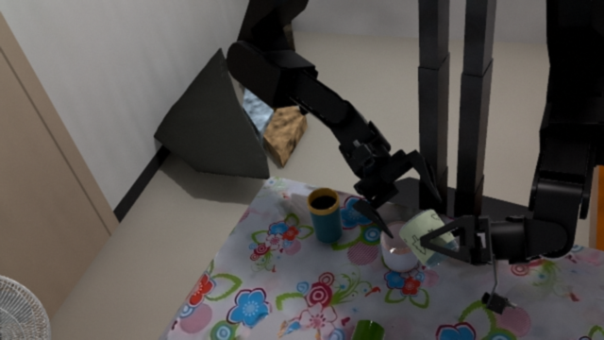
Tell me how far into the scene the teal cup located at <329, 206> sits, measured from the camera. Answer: 1.14 metres.
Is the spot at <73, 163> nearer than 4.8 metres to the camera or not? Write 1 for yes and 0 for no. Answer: 1
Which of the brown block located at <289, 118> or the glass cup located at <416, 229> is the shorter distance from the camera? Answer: The glass cup.
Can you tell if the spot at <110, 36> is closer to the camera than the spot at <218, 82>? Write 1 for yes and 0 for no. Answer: 1
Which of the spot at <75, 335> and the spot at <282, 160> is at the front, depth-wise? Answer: The spot at <75, 335>.
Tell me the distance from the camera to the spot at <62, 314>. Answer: 2.05 metres.
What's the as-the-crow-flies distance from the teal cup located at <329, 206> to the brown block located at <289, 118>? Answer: 1.46 metres.
